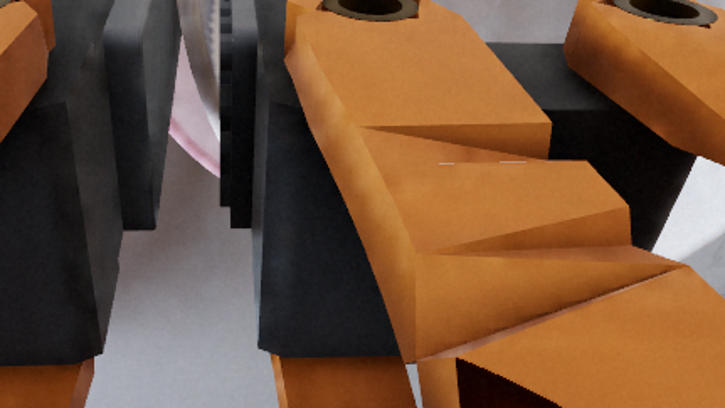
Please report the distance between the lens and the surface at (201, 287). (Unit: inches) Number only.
11
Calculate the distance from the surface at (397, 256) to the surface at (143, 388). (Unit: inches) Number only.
12
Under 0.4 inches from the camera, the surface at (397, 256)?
nope
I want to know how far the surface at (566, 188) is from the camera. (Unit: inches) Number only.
1
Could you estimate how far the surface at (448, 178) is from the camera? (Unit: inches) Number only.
1
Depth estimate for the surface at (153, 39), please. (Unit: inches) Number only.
2
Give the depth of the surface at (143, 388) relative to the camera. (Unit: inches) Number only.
11
